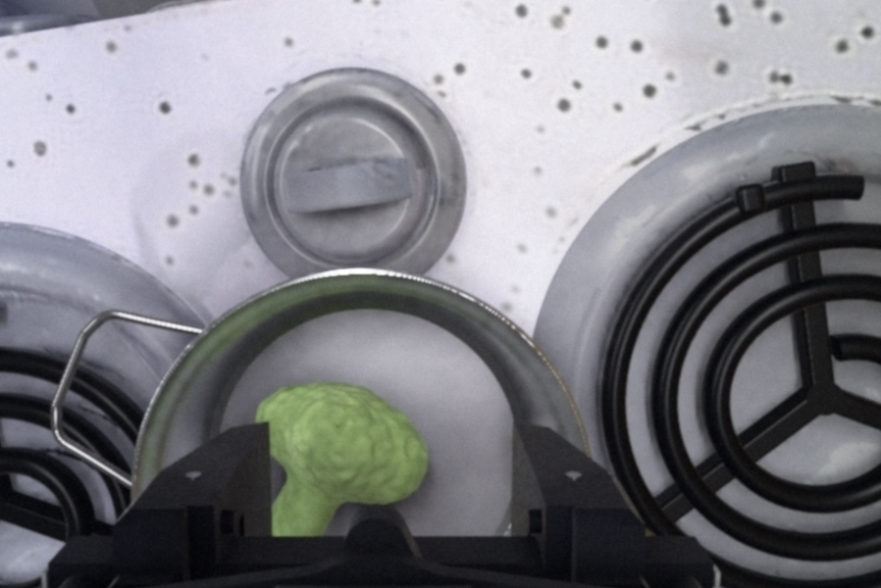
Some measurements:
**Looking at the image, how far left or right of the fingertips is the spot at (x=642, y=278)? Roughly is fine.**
6 cm to the right

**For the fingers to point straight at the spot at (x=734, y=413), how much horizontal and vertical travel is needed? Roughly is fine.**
8 cm to the right, 0 cm up

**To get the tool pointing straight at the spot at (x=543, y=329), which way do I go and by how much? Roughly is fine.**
4 cm to the right, 2 cm up

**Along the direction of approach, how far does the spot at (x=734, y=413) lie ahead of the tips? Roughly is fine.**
4 cm

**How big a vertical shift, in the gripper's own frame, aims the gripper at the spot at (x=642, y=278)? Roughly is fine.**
4 cm up

